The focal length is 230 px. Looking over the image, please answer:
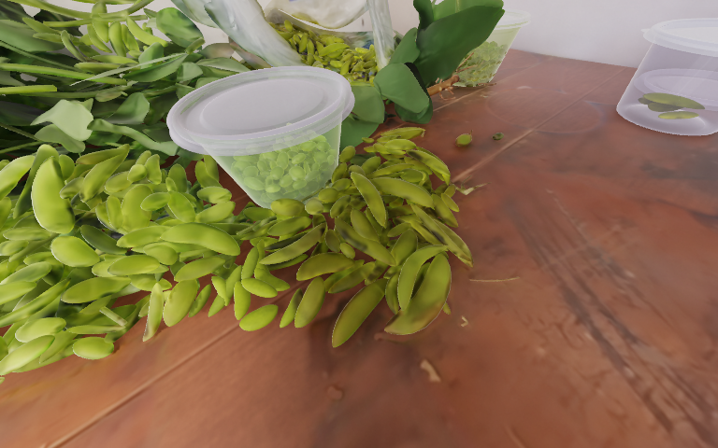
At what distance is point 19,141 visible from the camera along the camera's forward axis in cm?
23.2

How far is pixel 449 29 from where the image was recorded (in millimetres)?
246

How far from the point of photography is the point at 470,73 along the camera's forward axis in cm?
31.2

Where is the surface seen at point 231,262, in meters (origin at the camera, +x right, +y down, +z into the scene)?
(-0.080, 0.024, 0.142)

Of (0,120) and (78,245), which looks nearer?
(78,245)

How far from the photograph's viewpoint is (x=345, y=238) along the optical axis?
134 mm

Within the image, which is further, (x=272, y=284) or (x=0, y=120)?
(x=0, y=120)

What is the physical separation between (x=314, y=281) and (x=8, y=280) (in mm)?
147

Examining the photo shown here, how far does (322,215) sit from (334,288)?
2.45 inches

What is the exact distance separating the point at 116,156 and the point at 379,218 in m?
0.173

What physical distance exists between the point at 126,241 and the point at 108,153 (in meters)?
0.075

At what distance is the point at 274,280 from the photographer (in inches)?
5.31

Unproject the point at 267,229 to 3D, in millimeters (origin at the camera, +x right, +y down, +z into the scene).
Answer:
(-63, 4, 157)

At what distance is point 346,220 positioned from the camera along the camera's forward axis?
167 mm

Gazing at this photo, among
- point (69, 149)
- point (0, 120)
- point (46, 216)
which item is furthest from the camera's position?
point (0, 120)

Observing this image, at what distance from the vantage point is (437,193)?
0.182 metres

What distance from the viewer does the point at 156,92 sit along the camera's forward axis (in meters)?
0.175

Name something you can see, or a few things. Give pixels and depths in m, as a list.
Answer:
- translucent lid [697, 29]: 0.217 m
- bean pod [315, 267]: 0.130 m
